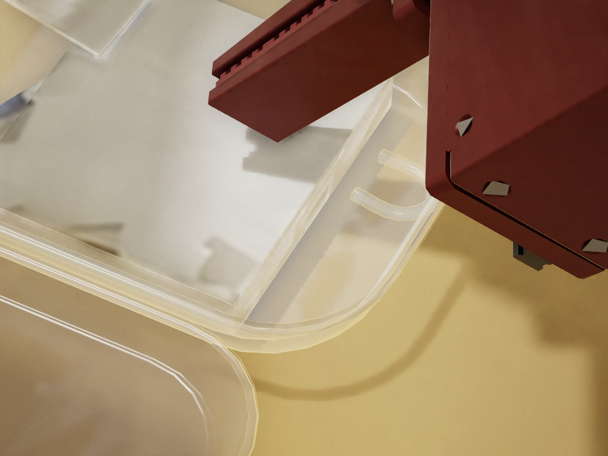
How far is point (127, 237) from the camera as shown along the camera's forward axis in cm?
46.5

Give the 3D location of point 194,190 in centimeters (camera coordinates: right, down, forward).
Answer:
(-2.7, -0.9, 47.2)

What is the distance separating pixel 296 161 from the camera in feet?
1.566

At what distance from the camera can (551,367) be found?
0.465m

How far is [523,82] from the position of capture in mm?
344

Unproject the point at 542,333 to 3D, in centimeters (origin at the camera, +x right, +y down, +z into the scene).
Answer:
(5.8, 2.6, 47.1)

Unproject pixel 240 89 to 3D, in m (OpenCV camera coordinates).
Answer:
(-0.015, -0.033, 0.453)

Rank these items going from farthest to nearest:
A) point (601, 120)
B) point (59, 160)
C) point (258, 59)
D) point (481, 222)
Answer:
point (59, 160)
point (258, 59)
point (481, 222)
point (601, 120)

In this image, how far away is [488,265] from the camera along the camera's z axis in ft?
1.580

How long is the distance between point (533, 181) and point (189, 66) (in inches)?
6.46

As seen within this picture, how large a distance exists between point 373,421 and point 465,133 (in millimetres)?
121

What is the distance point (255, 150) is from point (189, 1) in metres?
0.051

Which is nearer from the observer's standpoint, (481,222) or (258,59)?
(481,222)

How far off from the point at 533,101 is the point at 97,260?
0.160 m

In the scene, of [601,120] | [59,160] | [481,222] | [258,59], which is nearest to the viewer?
[601,120]

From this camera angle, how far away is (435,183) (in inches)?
13.93

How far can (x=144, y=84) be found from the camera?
491 millimetres

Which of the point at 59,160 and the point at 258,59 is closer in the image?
the point at 258,59

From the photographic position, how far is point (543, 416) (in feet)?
1.503

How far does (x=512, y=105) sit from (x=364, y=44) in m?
0.094

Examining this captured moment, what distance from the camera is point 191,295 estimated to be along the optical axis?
46.0 centimetres

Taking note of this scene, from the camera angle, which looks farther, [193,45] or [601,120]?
[193,45]

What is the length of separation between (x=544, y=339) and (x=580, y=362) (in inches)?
0.42
